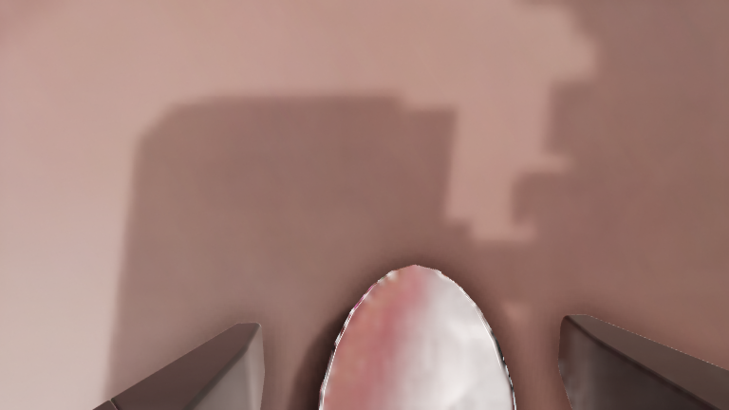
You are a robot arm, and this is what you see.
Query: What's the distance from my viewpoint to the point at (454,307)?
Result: around 115 mm
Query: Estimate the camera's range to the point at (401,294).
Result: around 115 mm
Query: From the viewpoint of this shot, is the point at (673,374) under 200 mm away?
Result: yes
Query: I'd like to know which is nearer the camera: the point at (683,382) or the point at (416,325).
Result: the point at (683,382)
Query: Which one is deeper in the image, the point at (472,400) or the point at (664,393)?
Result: the point at (472,400)
